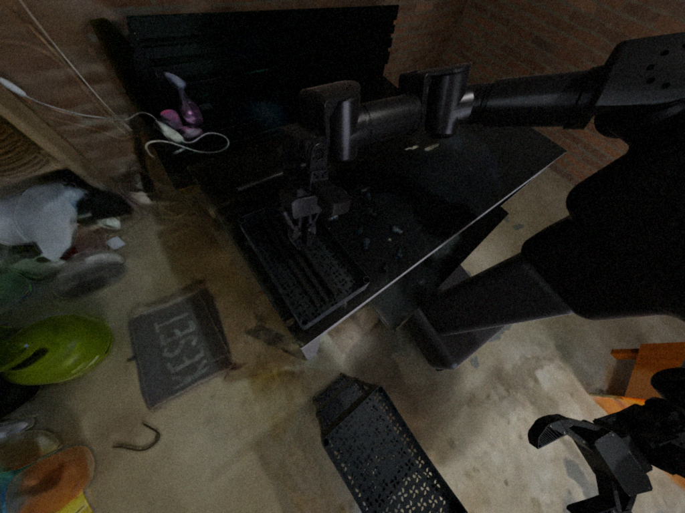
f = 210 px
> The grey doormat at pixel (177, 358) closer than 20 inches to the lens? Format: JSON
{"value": false}
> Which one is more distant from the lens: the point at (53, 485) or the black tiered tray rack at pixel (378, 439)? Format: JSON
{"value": "point at (53, 485)"}
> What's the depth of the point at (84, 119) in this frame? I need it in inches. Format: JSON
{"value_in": 40.6}
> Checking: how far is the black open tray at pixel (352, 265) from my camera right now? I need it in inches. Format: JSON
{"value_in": 21.8}
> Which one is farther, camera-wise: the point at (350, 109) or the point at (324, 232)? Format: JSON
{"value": "point at (324, 232)"}
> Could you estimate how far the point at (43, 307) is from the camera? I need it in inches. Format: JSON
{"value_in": 40.9}
